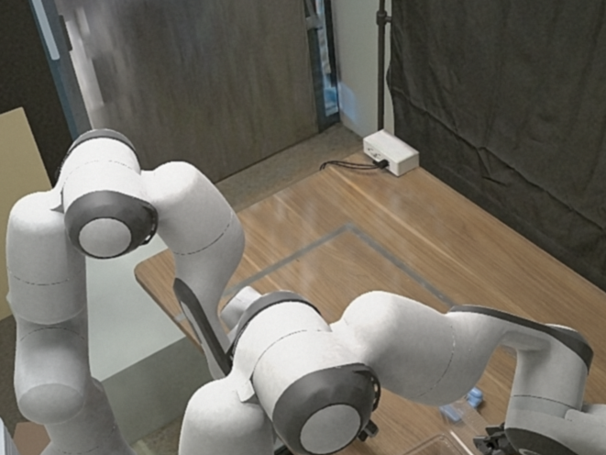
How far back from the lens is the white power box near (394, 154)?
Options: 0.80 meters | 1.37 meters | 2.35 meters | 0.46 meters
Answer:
2.35 meters
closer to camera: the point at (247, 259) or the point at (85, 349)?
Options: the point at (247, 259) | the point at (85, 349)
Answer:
the point at (85, 349)
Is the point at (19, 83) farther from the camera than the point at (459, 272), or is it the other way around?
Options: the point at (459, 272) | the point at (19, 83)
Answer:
the point at (19, 83)
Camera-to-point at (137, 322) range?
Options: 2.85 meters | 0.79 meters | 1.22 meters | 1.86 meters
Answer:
2.85 meters
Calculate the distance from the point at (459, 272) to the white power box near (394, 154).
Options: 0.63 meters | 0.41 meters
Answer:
0.41 meters
